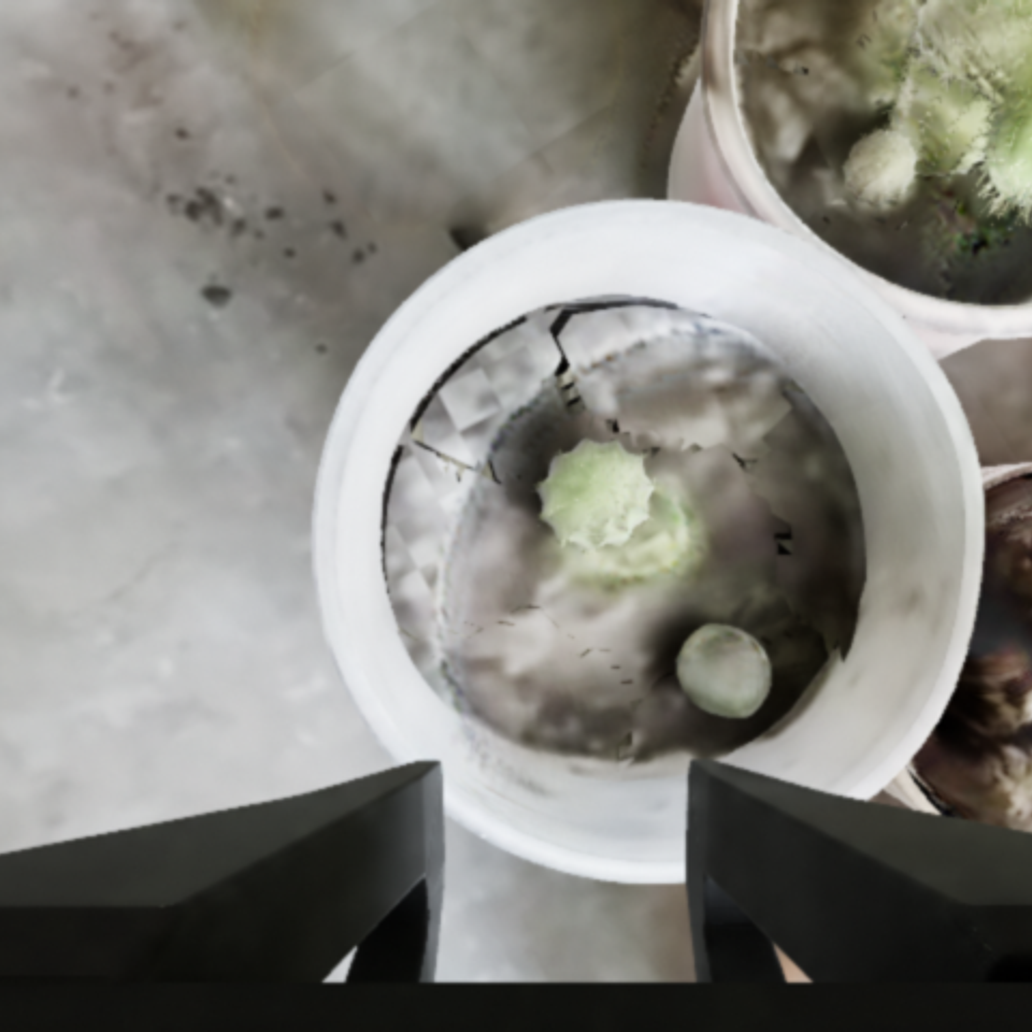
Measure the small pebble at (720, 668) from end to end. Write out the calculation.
True size ≈ 1.8 cm
Edge pixels: (683, 644), (765, 698)
Size in the image = √((765 − 683)² + (698 − 644)²) = 98 px
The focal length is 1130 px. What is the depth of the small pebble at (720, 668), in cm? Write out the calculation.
Distance = focal length × true size ÷ size in the image = 1130 × 1.8 ÷ 98 = 20.8 cm
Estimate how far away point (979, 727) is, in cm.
23.9
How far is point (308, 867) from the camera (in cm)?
6.7
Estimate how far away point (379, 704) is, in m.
0.171
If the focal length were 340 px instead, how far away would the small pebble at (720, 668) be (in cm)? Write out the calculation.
Distance = focal length × true size ÷ size in the image = 340 × 1.8 ÷ 98 = 6.2 cm
